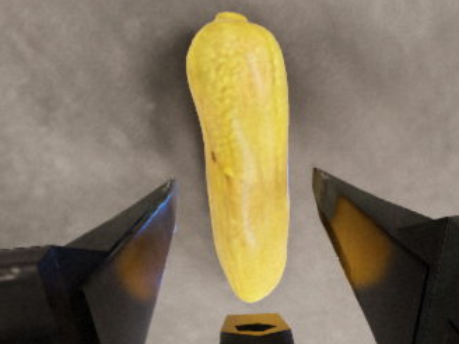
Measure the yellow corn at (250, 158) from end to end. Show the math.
Real span ≈ 12.3 cm
Endpoints: (226, 12), (272, 290)
Span in pixels = √((272 - 226)² + (290 - 12)²) = 282 px
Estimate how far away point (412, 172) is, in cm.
16.2
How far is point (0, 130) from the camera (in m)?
0.151
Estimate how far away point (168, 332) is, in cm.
17.5
